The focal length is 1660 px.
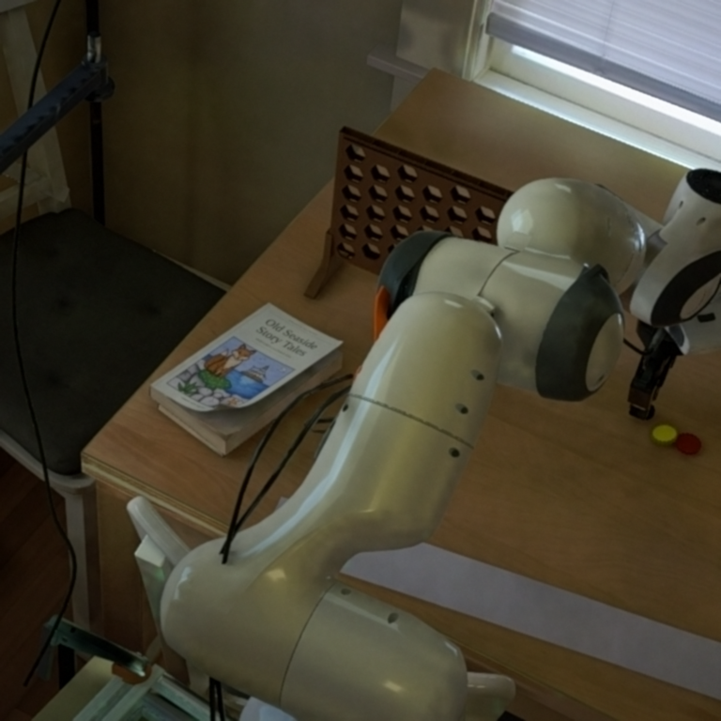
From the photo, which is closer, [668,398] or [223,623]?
[223,623]

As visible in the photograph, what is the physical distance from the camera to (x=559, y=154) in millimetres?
2373

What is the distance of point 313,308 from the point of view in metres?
2.115

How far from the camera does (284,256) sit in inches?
85.71

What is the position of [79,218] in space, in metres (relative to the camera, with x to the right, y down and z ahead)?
(-0.438, -0.221, 2.589)

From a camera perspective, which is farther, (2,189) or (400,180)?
(2,189)

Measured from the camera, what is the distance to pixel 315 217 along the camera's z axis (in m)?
2.236

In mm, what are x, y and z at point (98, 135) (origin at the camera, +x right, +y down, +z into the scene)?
(-426, -365, 2700)

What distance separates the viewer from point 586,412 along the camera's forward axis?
203.1cm

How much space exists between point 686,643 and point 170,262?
1.077m

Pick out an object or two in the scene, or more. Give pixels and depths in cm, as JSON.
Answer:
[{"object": "brown game rack", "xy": [376, 147], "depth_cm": 196.2}, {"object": "book", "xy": [231, 377], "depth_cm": 194.4}, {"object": "white paper strip", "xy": [701, 664], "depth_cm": 178.8}]

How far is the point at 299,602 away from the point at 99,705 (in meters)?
0.466

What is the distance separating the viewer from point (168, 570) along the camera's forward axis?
5.460 feet

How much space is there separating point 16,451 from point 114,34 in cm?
88.9

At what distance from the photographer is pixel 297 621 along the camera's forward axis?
126.9cm

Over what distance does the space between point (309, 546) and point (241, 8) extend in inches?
61.98

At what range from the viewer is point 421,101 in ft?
7.972

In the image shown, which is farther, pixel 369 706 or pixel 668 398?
pixel 668 398
